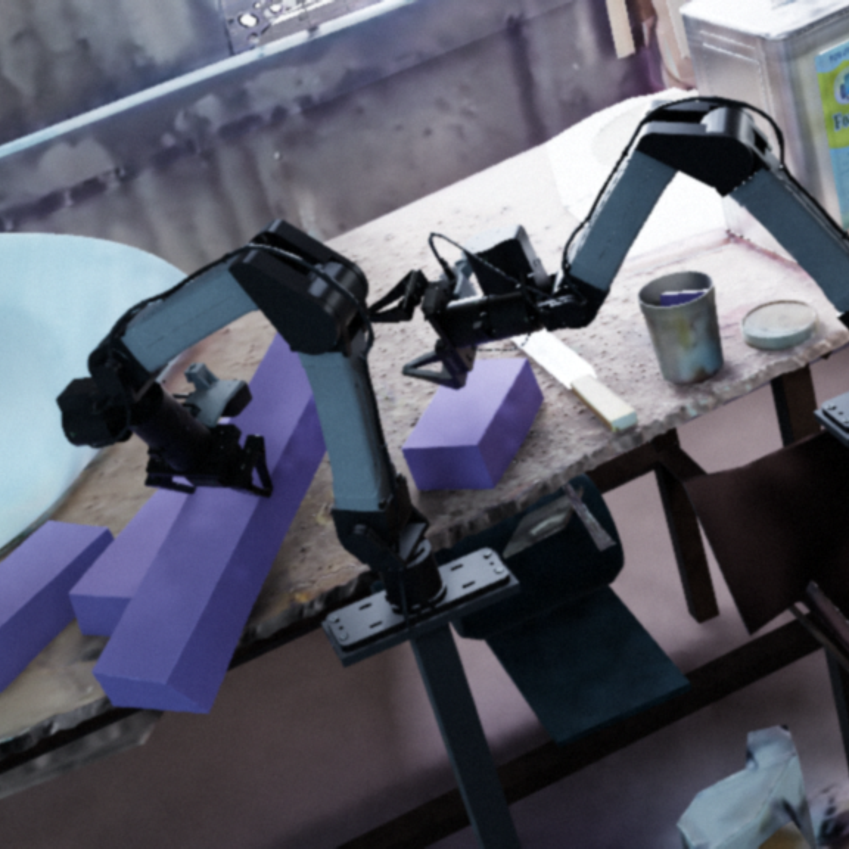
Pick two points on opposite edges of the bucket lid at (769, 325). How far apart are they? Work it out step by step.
True size ≈ 10.0 cm
Opposite edges: (739, 325), (819, 325)
Apparent size = 819 - 739 = 80 px
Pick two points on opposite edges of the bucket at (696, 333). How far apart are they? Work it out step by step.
True size ≈ 14.5 cm
Opposite edges: (672, 272), (694, 384)
Apparent size = √((694 - 672)² + (384 - 272)²) = 114 px
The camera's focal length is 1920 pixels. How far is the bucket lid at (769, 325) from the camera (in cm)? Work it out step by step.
Depth = focal length · true size / apparent size = 1920 · 10.0 / 80 = 240.0 cm
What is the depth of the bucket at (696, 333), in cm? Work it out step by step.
Depth = focal length · true size / apparent size = 1920 · 14.5 / 114 = 244.2 cm
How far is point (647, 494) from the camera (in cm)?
384.1
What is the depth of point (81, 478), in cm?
254.5
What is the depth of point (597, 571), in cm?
287.4
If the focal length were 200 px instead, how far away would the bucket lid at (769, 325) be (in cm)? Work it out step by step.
Depth = focal length · true size / apparent size = 200 · 10.0 / 80 = 25.0 cm
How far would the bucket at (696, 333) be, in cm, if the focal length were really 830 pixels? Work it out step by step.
Depth = focal length · true size / apparent size = 830 · 14.5 / 114 = 105.6 cm
